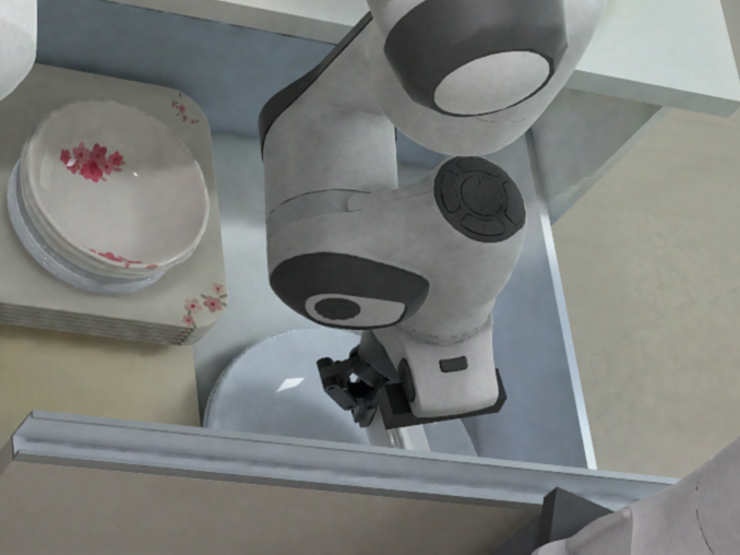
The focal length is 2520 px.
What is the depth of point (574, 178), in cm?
217.8
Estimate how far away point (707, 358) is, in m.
3.126
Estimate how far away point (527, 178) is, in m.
2.229
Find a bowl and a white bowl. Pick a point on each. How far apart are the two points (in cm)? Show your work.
Bowl: pixel (52, 241), depth ≈ 199.8 cm
White bowl: pixel (118, 200), depth ≈ 209.0 cm
Difference across the image ≈ 5.4 cm
Depth difference = 209.0 - 199.8 = 9.2 cm
Total distance = √(difference across the image² + depth difference²) = √(5.4² + 9.2²) = 10.7 cm
